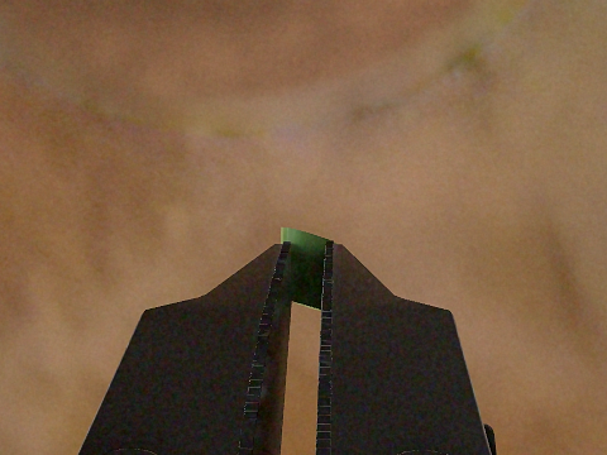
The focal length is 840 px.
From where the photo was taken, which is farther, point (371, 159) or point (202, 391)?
point (371, 159)

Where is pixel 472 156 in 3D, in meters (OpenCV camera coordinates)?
(0.040, -0.017, 0.195)

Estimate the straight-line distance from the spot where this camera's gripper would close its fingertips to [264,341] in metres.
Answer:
0.044

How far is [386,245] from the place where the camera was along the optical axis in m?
0.193

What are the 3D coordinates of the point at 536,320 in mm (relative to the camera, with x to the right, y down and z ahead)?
(53, 21, 189)

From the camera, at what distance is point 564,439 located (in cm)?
18.4

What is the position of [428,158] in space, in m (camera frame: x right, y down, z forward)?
(0.029, -0.016, 0.196)

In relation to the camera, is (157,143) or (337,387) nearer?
(337,387)

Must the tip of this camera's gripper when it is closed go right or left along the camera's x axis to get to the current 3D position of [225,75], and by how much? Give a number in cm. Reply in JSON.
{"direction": "left", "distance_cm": 2.0}

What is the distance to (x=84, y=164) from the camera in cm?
20.0

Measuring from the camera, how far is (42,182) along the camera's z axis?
7.85 inches

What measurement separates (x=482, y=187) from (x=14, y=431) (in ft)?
0.394

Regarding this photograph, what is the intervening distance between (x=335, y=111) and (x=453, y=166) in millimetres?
31

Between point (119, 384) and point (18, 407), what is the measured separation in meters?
0.132

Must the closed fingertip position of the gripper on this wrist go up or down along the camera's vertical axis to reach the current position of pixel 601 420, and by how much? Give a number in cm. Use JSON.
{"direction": "down", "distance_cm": 3.9}

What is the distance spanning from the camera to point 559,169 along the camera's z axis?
0.194 m

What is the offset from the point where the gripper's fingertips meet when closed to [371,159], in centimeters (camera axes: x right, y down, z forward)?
(1.5, -2.0, 7.5)

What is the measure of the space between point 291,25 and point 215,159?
37mm

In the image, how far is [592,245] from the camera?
0.191 metres

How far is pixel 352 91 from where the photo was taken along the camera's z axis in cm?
19.9

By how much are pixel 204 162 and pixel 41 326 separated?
5.3 centimetres

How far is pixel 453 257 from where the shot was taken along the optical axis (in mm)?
192

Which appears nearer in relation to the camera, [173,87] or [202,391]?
[202,391]

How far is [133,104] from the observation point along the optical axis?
0.201m
